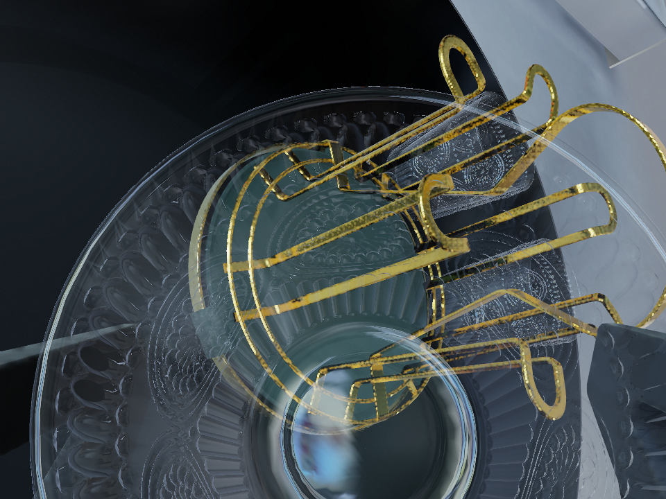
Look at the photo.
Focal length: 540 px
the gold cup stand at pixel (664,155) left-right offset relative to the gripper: 12 cm to the right.
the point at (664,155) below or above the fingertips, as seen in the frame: Above.
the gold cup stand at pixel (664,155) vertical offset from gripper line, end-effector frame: 1 cm up.
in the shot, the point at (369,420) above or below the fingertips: Below.
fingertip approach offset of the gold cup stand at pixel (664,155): 13 cm.
